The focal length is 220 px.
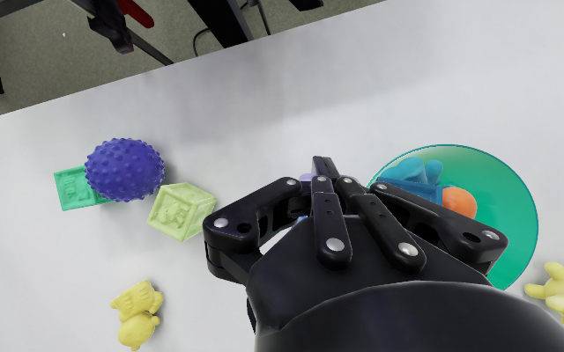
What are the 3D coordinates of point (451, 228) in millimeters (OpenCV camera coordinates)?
(72, 22, 92)

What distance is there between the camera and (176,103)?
12.53 inches

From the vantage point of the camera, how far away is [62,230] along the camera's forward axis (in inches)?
14.10

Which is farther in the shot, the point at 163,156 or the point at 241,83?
the point at 163,156

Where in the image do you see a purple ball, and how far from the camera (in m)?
(122, 158), 0.253 m

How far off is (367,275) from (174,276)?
34.7cm

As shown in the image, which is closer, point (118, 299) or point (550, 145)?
point (550, 145)

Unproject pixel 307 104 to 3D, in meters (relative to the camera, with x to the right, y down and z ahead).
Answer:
(0.035, -0.097, 0.292)

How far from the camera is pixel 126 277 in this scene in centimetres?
34.5

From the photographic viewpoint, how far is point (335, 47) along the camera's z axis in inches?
11.14

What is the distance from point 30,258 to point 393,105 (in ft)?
2.047

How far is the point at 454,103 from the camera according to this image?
10.49 inches

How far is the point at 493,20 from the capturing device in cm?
25.6

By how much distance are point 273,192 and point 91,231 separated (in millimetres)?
396

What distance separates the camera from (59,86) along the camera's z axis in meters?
1.078

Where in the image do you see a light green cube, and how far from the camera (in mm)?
(169,209), 271 mm

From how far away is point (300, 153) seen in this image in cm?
29.6

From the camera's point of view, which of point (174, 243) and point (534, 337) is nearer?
point (534, 337)

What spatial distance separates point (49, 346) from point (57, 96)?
4.018 feet
